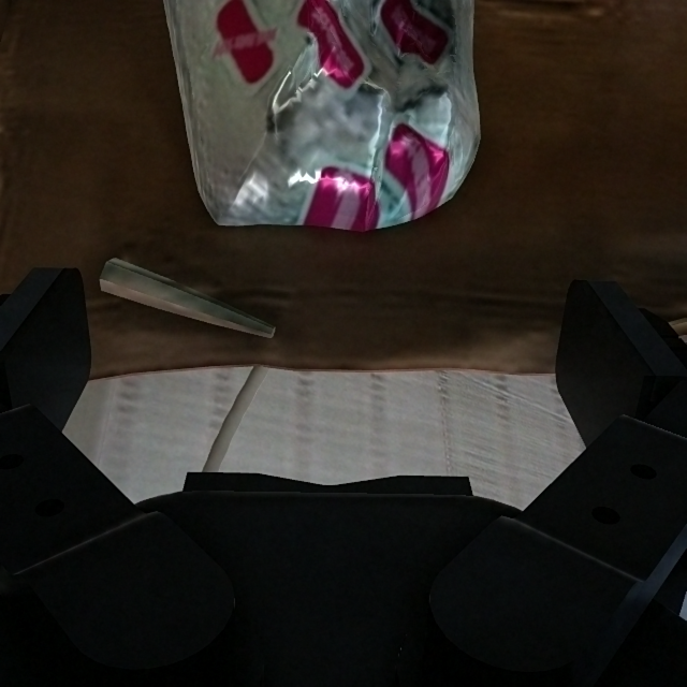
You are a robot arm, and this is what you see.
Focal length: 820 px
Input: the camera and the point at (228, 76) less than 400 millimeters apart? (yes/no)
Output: yes
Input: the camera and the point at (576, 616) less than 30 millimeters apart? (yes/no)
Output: no
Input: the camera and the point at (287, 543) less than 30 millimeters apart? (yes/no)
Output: no
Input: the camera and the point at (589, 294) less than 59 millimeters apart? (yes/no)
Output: no
